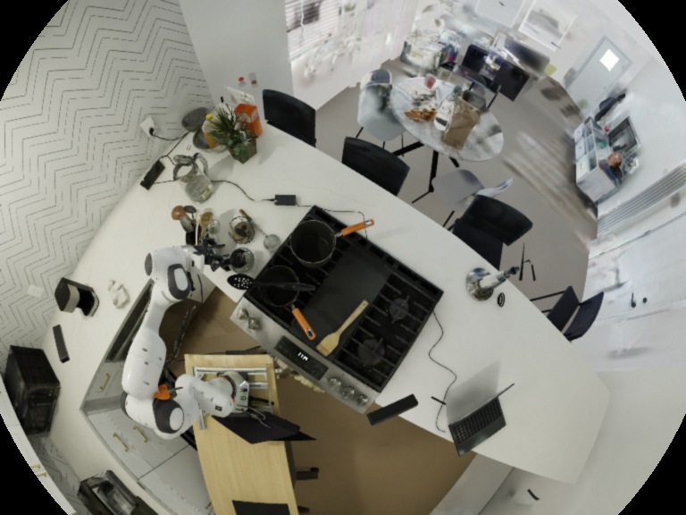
Estimate the true distance between the potted plant at column 235, row 144 and pixel column 197, row 478. Measure in meters. Leave out the unit. 2.229
Can you measure the stovetop at column 359, row 375 to the dark saucepan at column 317, row 240? Measure in meters. Leave out the unit. 0.638
How far apart are the griddle plate at column 325, row 317 and the glass jug at column 190, row 178 in real space, point to point? Measure in meters. Leave out the unit. 0.929
How far does the griddle plate at column 325, row 317 lie from the point of view of this shot? Measure in meters. Leave out the unit. 1.111
What's the straight distance from pixel column 347, row 255 over to pixel column 330, row 420? Measure in meters. Leave out the unit. 1.423
